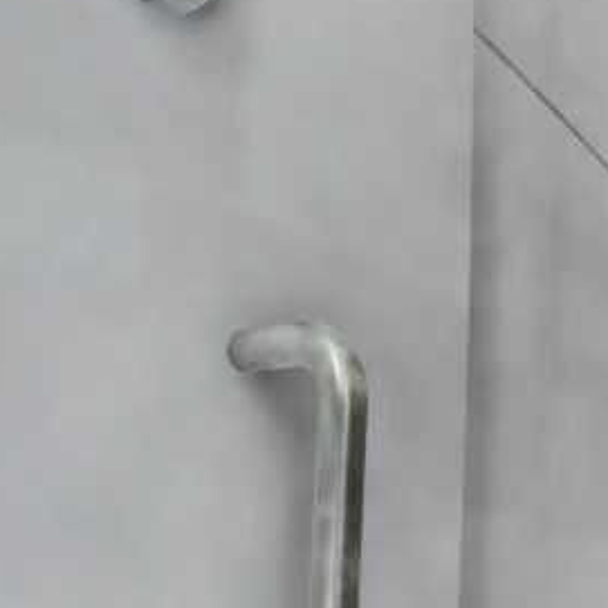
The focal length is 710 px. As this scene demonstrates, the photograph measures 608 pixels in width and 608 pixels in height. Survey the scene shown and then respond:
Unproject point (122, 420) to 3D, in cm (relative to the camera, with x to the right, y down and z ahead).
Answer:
(-3.0, 1.8, 11.3)

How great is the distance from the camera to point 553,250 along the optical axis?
0.281 metres

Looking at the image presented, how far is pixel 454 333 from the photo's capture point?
7.32 inches

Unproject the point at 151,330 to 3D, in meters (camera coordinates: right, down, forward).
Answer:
(-0.026, 0.004, 0.119)

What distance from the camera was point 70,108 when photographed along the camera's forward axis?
0.112 m

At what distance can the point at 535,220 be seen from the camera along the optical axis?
27.2 centimetres

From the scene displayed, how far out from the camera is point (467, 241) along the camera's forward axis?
0.646ft

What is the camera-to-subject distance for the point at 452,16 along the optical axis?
0.208m

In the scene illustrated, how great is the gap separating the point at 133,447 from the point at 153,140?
0.053 metres

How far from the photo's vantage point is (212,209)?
132 mm

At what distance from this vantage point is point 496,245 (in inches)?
9.67

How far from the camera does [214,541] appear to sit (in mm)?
122

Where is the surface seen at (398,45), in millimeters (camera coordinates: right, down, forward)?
(24, -70, 184)
